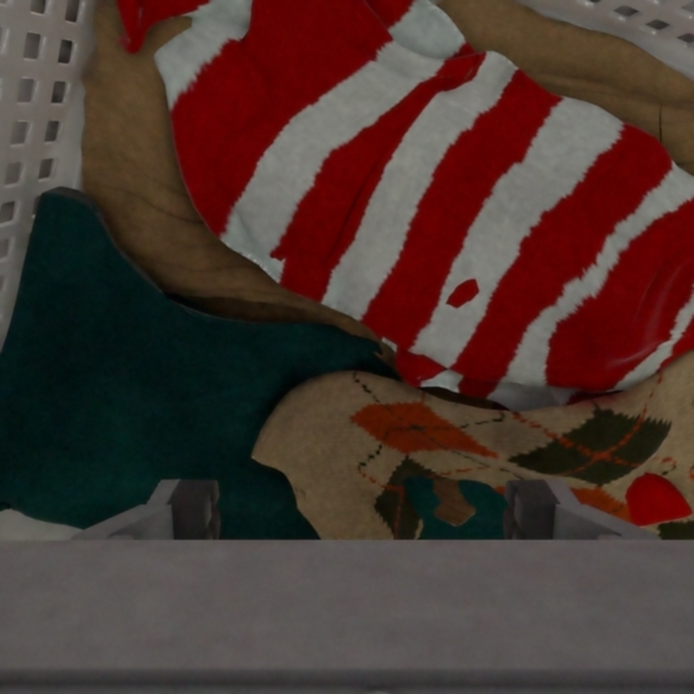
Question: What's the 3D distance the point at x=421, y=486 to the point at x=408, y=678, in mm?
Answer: My estimate is 129 mm.

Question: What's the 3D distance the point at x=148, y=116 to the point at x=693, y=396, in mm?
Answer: My estimate is 181 mm.

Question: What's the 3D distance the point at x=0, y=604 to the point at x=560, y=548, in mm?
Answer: My estimate is 100 mm.

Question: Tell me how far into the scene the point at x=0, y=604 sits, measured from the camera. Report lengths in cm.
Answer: 11.2 cm or so.

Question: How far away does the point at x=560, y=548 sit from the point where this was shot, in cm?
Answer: 12.9 cm from the camera.

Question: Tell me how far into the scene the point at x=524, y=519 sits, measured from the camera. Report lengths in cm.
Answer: The camera is 16.7 cm from the point at x=524, y=519.

